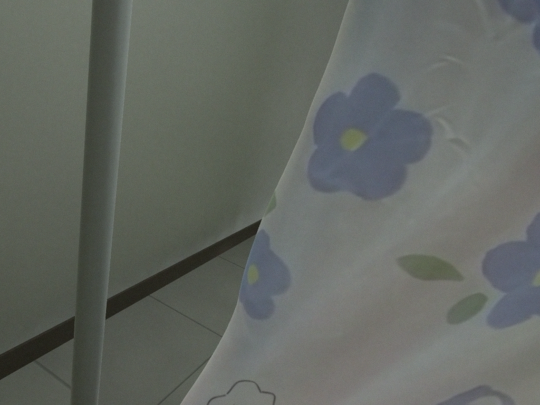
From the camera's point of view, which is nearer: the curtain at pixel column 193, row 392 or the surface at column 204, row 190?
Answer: curtain at pixel column 193, row 392
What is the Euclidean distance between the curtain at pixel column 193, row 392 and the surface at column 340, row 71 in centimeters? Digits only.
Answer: 45
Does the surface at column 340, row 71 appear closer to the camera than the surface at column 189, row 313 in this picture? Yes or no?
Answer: Yes
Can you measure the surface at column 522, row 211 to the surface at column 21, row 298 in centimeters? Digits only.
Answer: 155
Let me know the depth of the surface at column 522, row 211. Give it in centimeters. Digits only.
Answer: 34
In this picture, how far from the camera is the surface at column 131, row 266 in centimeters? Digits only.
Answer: 188
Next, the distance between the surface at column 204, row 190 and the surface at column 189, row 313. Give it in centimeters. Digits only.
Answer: 64
